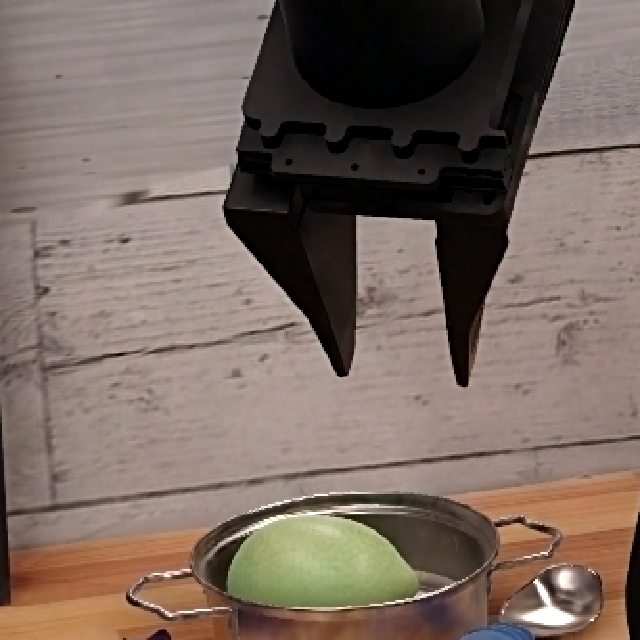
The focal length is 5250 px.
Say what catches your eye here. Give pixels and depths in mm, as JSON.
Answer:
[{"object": "silver metal pot", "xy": [378, 637], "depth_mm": 1654}]

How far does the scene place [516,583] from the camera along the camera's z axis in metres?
1.738

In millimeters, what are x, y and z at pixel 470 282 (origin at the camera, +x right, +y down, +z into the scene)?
(44, -11, 1540)

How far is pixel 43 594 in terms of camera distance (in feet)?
5.761

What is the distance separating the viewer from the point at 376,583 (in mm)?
1665

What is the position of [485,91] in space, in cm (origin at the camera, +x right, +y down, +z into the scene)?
(4.8, -6.6, 152.1)

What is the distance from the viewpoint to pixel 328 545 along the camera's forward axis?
1.666 m

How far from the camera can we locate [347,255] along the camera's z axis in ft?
5.204

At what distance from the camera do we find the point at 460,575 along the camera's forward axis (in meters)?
1.720

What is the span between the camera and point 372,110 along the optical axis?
4.997ft

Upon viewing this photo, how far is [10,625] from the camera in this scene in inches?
68.21
